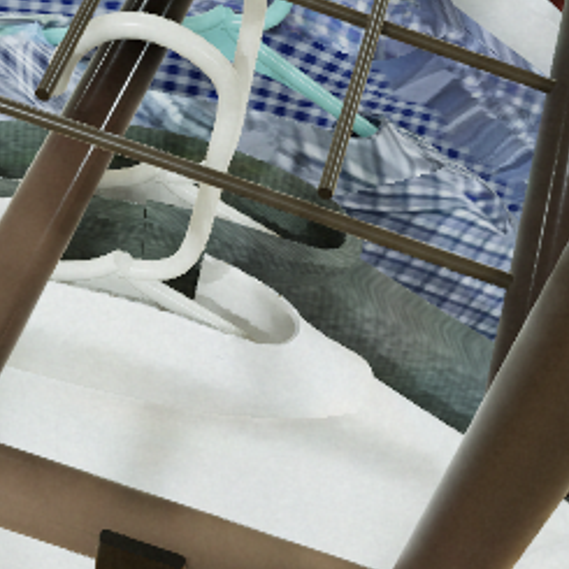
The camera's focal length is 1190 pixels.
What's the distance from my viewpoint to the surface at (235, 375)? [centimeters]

That's 40.1 centimeters.

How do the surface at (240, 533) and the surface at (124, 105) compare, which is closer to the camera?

The surface at (240, 533), I think.

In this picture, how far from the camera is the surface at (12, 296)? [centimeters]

Somewhere near 26.3 centimeters.

